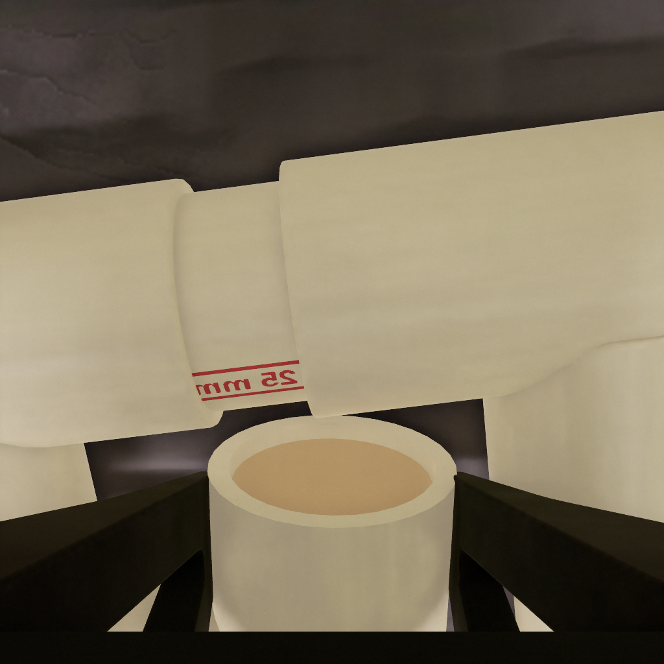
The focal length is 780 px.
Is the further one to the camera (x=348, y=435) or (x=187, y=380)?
(x=348, y=435)

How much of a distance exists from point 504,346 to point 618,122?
0.035 meters

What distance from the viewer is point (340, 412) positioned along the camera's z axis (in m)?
0.110

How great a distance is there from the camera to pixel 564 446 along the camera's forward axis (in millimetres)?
106

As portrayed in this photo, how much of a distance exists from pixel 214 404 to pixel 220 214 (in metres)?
0.027

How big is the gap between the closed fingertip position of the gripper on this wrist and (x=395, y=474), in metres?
0.014

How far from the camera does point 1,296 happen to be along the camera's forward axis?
99 mm

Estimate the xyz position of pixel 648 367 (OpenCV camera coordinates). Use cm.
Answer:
(4.1, 0.5, 10.0)

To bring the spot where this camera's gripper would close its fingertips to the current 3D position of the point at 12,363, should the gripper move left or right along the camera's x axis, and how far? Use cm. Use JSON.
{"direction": "left", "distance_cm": 4.1}

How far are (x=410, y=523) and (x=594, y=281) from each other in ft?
0.132

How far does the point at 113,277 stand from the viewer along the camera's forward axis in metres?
0.098

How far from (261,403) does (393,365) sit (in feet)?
0.072

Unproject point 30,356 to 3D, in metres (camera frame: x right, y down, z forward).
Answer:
(-0.038, 0.003, 0.099)

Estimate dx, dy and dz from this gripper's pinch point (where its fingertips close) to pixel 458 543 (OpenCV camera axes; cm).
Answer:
(1.8, 0.2, -1.5)

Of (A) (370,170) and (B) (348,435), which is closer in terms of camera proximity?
(A) (370,170)

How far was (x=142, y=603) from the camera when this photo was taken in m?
0.123

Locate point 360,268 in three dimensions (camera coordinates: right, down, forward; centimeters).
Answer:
(0.4, -0.8, 9.7)

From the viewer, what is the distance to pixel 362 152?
109 millimetres

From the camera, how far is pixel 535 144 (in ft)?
0.336

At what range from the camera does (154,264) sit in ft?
0.323

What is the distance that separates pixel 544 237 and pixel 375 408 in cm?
3.3

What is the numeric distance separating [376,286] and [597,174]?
0.031 metres

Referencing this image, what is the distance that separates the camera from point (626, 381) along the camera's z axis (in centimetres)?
10.1

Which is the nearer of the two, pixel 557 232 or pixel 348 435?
pixel 557 232
